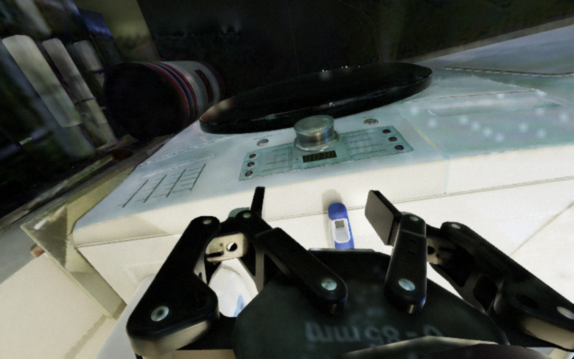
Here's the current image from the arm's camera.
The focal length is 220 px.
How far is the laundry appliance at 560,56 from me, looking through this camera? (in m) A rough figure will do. Roughly 0.54 meters from the viewpoint.
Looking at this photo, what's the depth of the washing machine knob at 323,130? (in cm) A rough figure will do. It's about 26 centimeters away.
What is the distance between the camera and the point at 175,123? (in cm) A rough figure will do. I'd estimate 72 centimeters.
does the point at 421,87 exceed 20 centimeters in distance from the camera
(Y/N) Y
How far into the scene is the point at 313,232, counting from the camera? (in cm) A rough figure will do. Estimated at 27 centimeters.
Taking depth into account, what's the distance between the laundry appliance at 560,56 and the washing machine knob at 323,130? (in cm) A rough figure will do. My estimate is 72 centimeters.
